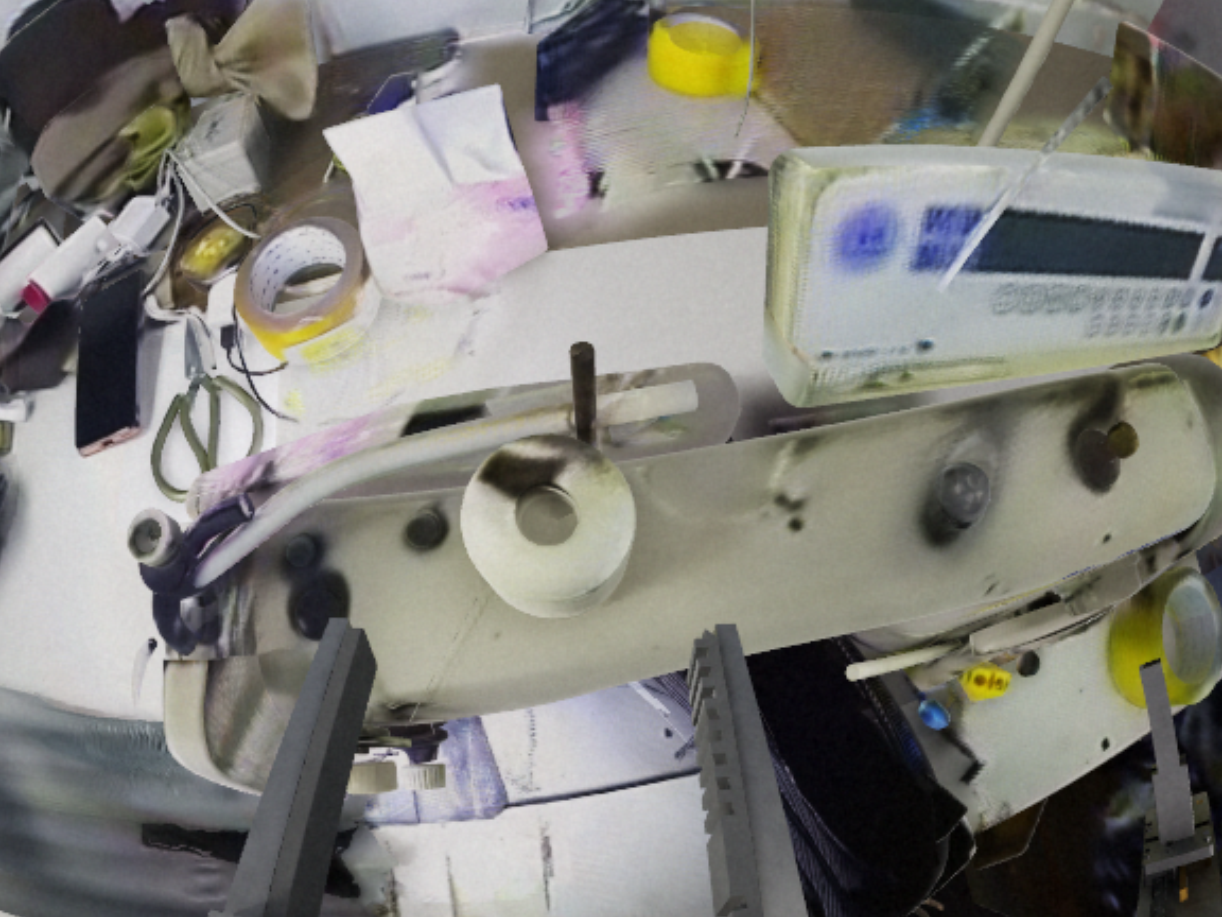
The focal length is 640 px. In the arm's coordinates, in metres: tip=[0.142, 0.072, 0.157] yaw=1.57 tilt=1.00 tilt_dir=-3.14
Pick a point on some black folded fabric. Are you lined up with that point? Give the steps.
Black folded fabric: at (853, 807)
Going straight down, the gripper lands at: (552, 674)
Offset right in the image ~ 0.151 m
Offset up in the image ~ -0.076 m
Image right, in the arm's axes = (cos(yaw), sin(yaw)) = (cos(1.57), sin(1.57)) = (0.001, 1.000)
Image up, in the arm's axes = (-sin(yaw), cos(yaw)) = (-1.000, 0.001)
Move = offset right * image right + offset up * image up = 0.151 * (0.001, 1.000) + (-0.076) * (-1.000, 0.001) = (0.076, 0.151) m
Goal = tip + move = (0.142, 0.072) + (0.076, 0.151) = (0.218, 0.223) m
Distance to move = sqrt(0.076**2 + 0.151**2) = 0.169 m
Lined up (within 0.02 m)? 0.169 >= 0.02, so no
